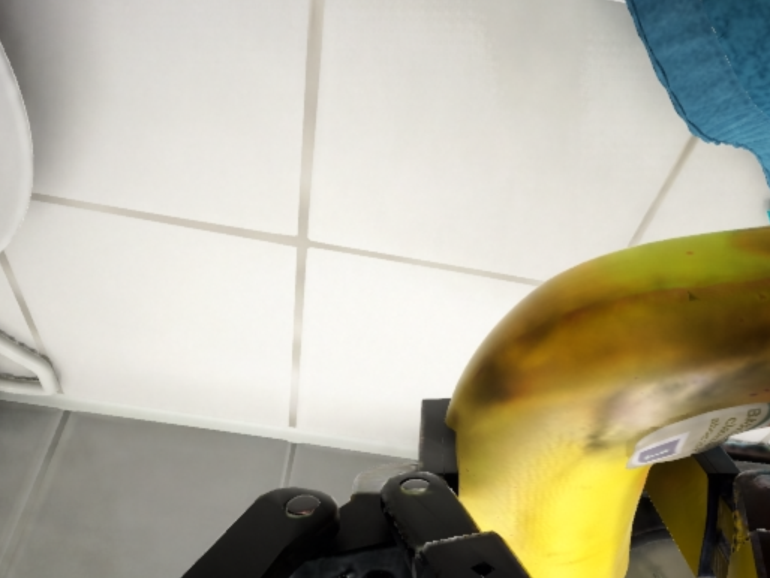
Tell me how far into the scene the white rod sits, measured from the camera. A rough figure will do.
~35cm
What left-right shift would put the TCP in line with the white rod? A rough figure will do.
Left: 22cm
